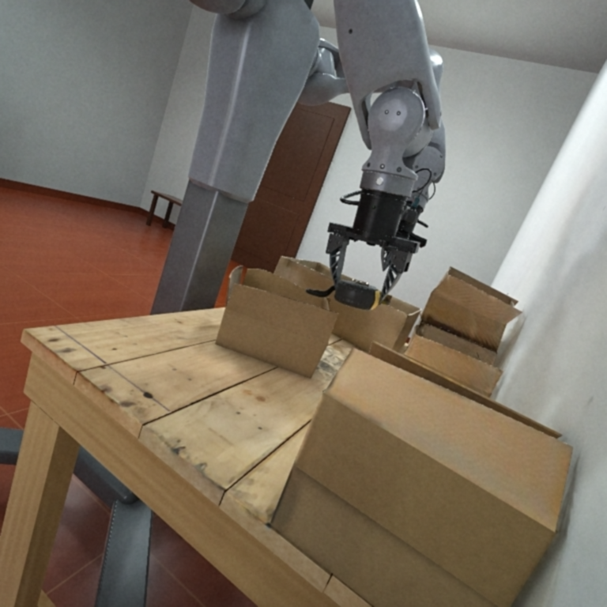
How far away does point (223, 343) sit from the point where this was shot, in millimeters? Somewhere near 625 mm.
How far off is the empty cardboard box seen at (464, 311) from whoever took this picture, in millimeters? Its depth is about 813 mm.
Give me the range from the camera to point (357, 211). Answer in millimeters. 567 mm.
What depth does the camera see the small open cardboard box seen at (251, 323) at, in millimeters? Approximately 618 mm.
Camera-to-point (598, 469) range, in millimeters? Somewhere near 234 mm.
